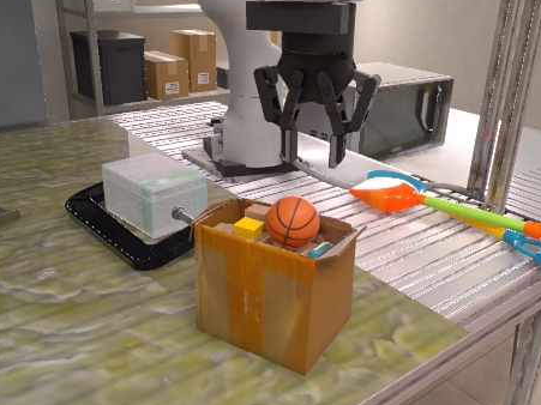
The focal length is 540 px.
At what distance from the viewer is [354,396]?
56.7cm

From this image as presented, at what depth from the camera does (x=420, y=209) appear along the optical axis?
101.9 cm

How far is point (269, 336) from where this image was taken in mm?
606

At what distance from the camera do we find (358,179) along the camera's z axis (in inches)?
45.23

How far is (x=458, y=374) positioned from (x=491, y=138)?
953 millimetres

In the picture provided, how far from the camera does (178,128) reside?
147.3 centimetres

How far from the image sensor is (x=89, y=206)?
937mm

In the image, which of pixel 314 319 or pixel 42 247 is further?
pixel 42 247

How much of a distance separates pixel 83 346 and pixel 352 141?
39.44 inches

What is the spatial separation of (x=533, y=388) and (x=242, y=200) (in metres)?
0.743

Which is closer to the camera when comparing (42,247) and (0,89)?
(42,247)

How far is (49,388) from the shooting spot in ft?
1.866

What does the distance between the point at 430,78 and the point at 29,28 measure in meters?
1.093

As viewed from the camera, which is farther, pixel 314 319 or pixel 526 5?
pixel 526 5

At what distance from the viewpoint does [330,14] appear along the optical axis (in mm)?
464

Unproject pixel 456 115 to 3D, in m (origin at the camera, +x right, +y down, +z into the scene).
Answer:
(0.737, -0.345, 2.114)

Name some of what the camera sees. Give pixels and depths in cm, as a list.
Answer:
- small orange toy basketball (296, 229): 59.0 cm
- cardboard box (240, 307): 62.0 cm
- white box (142, 183): 86.5 cm

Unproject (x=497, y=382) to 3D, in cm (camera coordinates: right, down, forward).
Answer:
(70.5, 56.1, 166.1)
